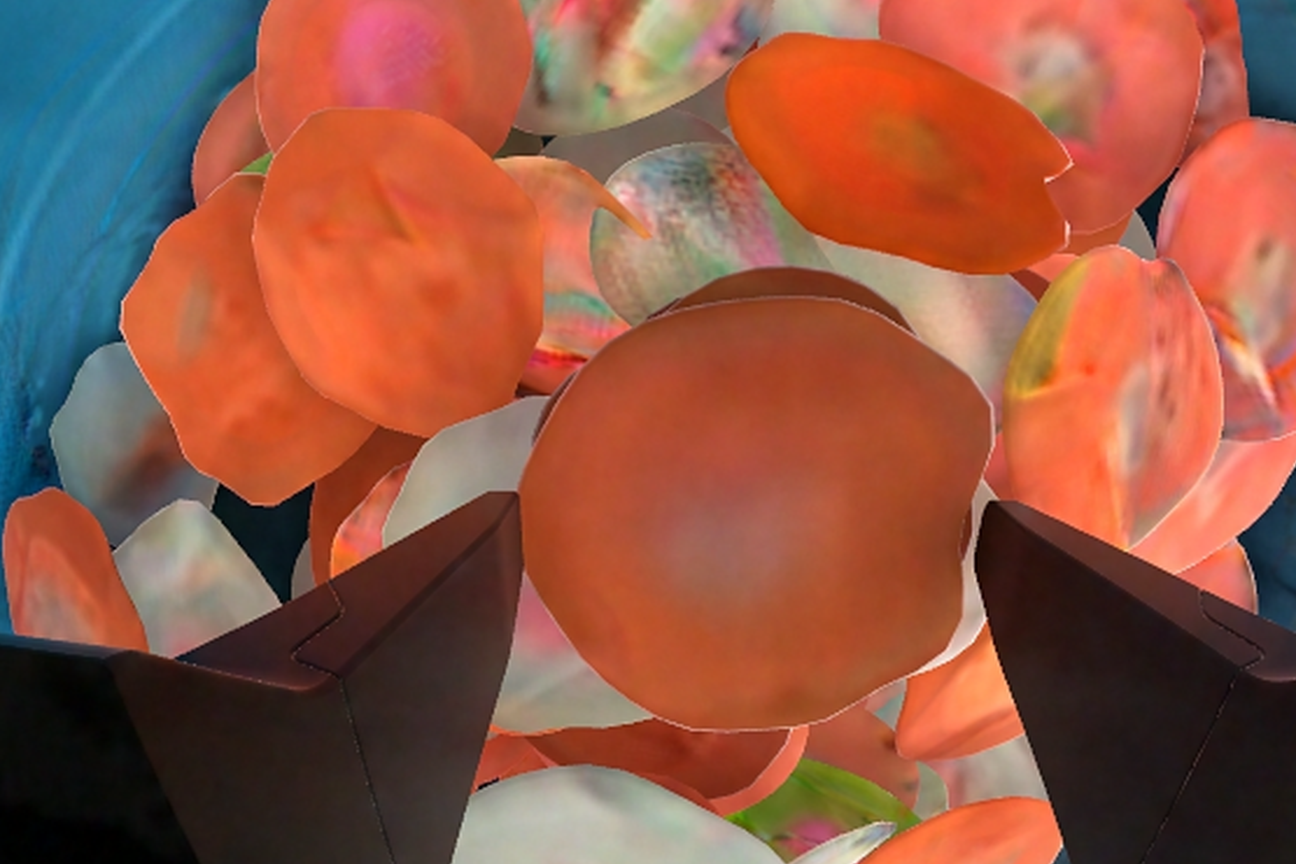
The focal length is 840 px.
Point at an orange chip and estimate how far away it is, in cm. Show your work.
Position in the image: (765, 462)
Edges: (519, 513), (966, 513)
Apparent size = 966 - 519 = 447 px
Physical size ≈ 5.8 cm
Distance = focal length · physical size / apparent size = 840 · 5.8 / 447 = 10.9 cm
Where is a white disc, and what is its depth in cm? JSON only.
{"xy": [618, 851], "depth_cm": 12.8}
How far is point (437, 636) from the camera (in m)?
0.08
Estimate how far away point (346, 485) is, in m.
0.17
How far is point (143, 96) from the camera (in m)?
0.15
